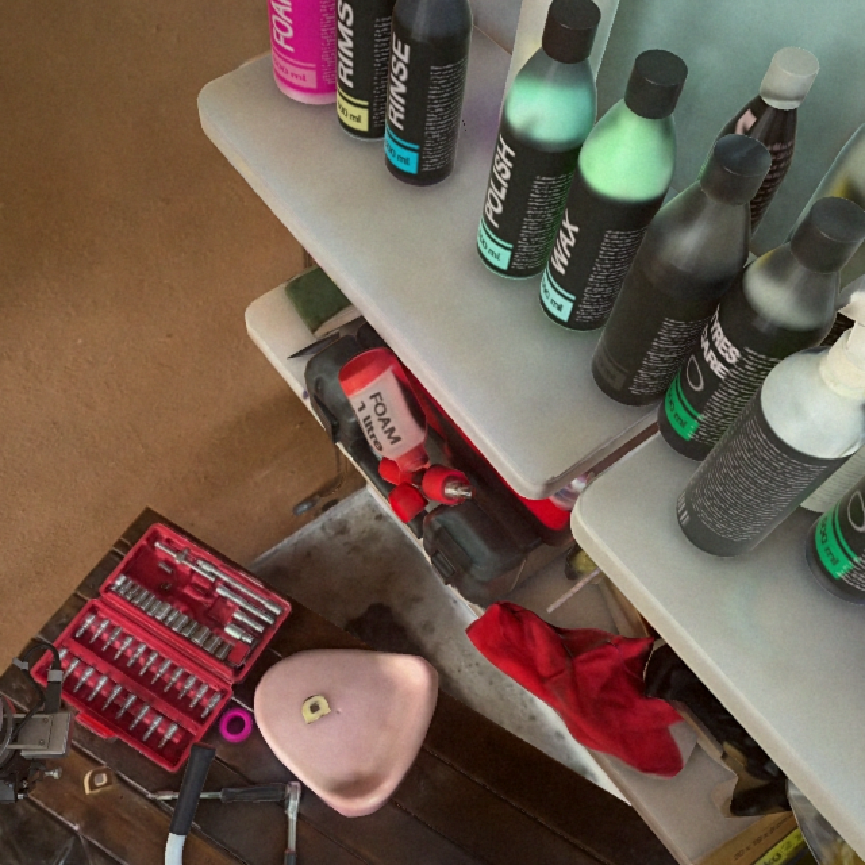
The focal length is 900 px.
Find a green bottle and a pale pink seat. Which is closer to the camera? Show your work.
Green bottle: pixel (607, 227), depth ≈ 62.6 cm
Pale pink seat: pixel (373, 768), depth ≈ 111.1 cm
Comparison: 62.6 < 111.1
Answer: green bottle
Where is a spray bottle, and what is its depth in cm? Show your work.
Position in the image: (787, 434)
Opposite edges: (736, 417), (809, 496)
Span in pixels = √((809 - 736)² + (496 - 417)²) = 108 px
True span ≈ 6.5 cm
Distance = focal length · true span / span in pixels = 900 · 6.5 / 108 = 54.2 cm
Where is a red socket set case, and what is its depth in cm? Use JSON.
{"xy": [143, 569], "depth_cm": 127.3}
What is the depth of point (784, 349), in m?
0.55
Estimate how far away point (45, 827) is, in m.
1.11
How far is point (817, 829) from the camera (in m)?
0.73
